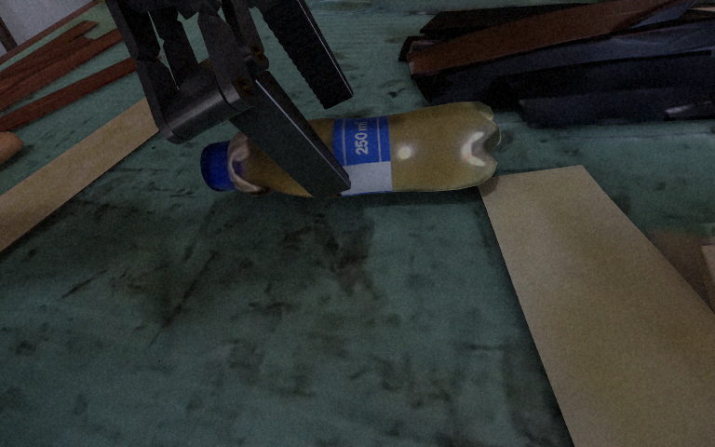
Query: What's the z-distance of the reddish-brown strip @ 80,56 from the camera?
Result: Roughly 38.9 cm.
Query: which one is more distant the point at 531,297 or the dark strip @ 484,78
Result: The dark strip @ 484,78.
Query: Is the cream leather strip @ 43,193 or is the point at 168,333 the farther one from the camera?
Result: The cream leather strip @ 43,193.
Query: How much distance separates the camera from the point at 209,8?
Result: Roughly 8.1 cm.
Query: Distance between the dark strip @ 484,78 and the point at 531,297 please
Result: Roughly 18.1 cm.
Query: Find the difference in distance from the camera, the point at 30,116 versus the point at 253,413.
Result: Roughly 17.5 cm.
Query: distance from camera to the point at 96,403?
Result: Roughly 14.8 cm.
